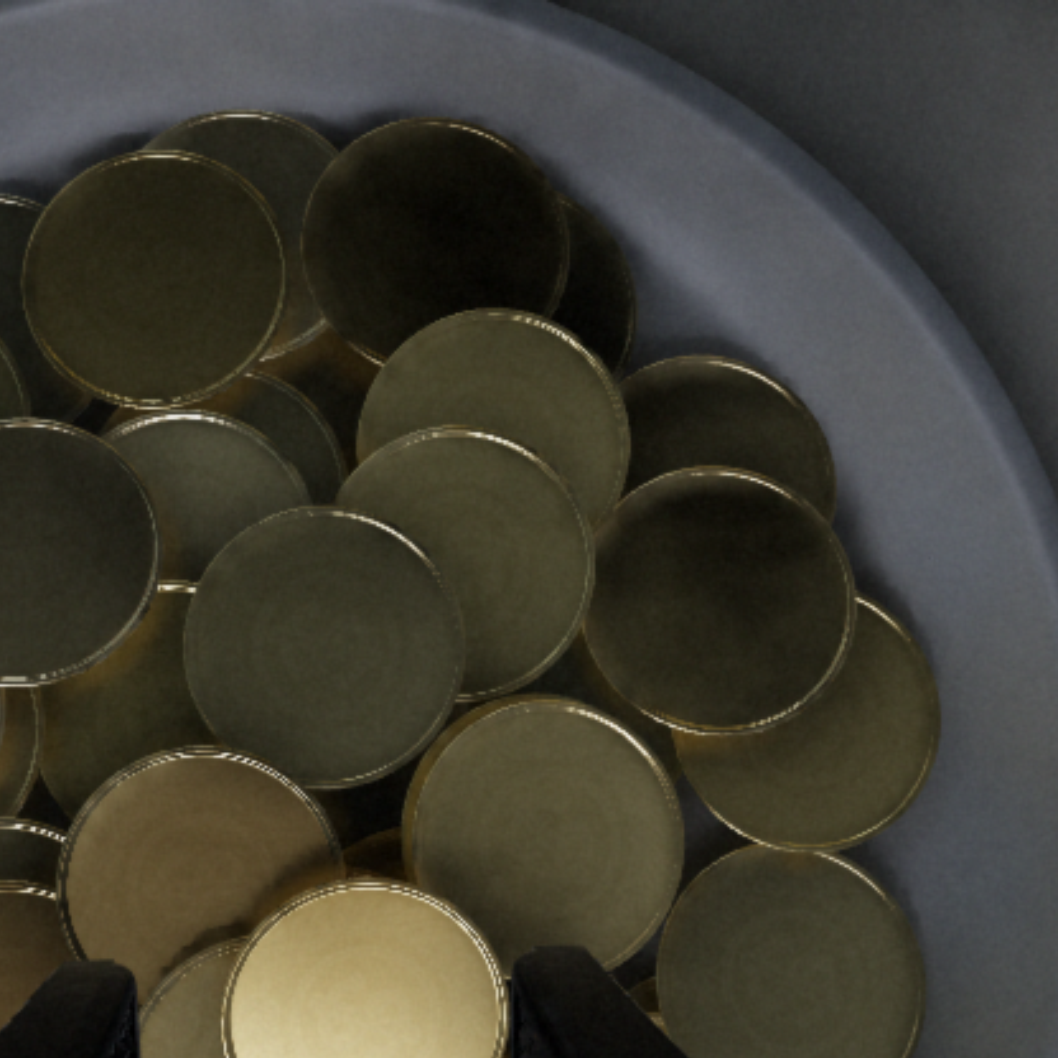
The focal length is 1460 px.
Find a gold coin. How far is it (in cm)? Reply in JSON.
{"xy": [408, 1023], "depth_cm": 17.0}
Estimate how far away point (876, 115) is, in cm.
19.4
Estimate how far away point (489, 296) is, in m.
0.182
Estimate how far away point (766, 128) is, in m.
0.175
